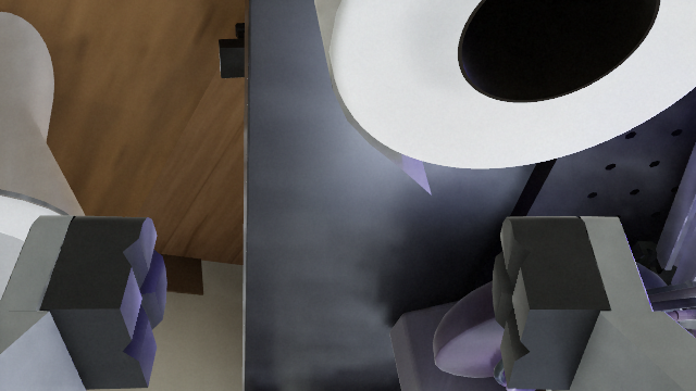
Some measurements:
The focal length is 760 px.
Is the gripper lined up with the surface at column 495, row 19 to within 3 cm?
=> nope
Is the gripper lined up with the surface at column 467, row 88 to within 2 cm?
=> nope
Is the surface at column 362, row 177 found on the right side of the jaws from the camera's view?
=> yep
What's the distance to the surface at column 467, row 88 from the camera position? Measure in cm. A rough figure will do. Number only.
=> 19
After going 19 cm forward, am I still short of the surface at column 495, row 19?
=> nope
In the direction the gripper is pointing, how far off is the surface at column 362, row 177? Measure in cm. A rough figure will do. Number only.
=> 21
